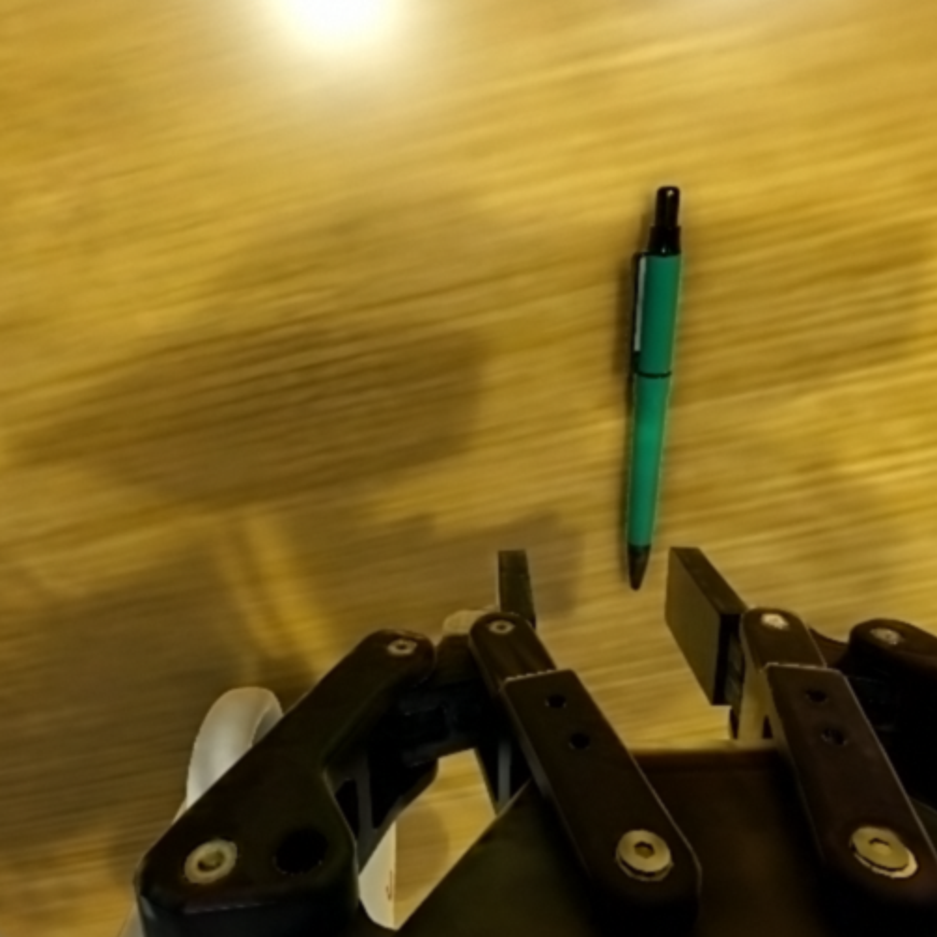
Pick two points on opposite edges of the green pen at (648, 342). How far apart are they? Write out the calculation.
Actual size ≈ 13.1 cm
Edge pixels: (628, 576), (663, 187)
Size in the image = √((663 - 628)² + (576 - 187)²) = 391 px
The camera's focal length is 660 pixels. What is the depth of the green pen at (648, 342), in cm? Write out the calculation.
Depth = focal length × actual size / size in the image = 660 × 13.1 / 391 = 22.1 cm
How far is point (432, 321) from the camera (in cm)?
20.8
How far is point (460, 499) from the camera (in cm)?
23.6
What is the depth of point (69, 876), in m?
0.319
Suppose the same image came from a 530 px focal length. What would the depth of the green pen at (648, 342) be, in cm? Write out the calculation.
Depth = focal length × actual size / size in the image = 530 × 13.1 / 391 = 17.8 cm
